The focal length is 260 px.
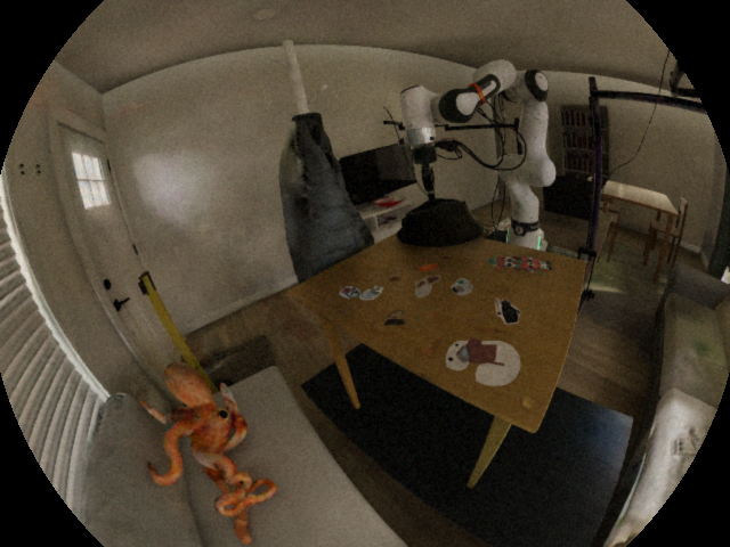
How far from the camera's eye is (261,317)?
226.6 cm

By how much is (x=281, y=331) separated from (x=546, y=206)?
2.201m

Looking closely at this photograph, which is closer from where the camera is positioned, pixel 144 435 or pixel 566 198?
pixel 144 435

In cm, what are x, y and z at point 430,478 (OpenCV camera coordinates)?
(19.2, 59.9, 58.1)

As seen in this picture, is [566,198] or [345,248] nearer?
[345,248]

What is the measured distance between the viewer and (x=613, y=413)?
0.519 m

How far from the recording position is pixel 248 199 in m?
2.211

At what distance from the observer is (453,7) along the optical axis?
3.883 ft

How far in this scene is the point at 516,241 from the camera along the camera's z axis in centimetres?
89.0

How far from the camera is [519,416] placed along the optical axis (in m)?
0.244

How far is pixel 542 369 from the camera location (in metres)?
0.292

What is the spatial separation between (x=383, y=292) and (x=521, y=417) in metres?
0.376

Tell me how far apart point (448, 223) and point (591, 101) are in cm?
77.7

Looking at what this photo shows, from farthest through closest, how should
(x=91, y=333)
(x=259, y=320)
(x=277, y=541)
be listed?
1. (x=259, y=320)
2. (x=91, y=333)
3. (x=277, y=541)

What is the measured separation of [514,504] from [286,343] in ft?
5.821

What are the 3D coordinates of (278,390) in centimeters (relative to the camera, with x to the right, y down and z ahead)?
(-36.6, 49.6, 98.9)

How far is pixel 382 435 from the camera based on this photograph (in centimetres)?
74.8

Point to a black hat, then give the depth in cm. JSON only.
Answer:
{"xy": [431, 217], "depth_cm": 70.6}

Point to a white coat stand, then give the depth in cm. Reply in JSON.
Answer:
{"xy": [297, 74], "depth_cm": 74.9}
